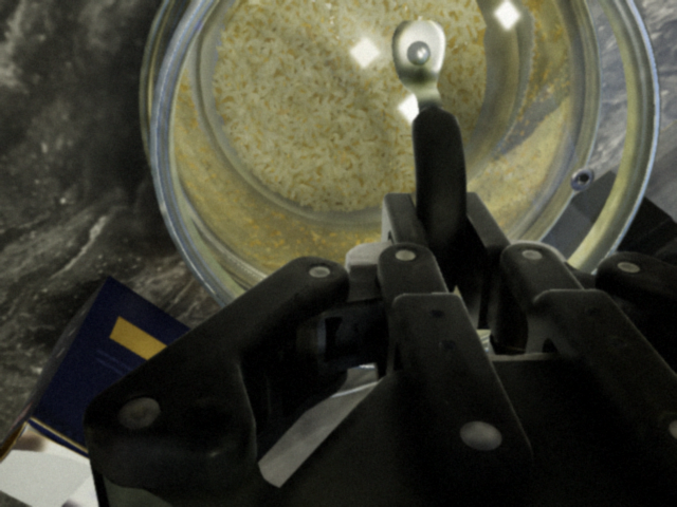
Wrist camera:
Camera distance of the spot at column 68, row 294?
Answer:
about 37.8 centimeters
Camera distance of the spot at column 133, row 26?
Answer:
about 30.7 centimeters
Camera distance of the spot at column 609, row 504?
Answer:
about 7.4 centimeters
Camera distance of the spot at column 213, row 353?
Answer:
about 9.6 centimeters
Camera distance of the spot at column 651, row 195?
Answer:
about 133.5 centimeters
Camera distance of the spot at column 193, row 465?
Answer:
about 8.0 centimeters
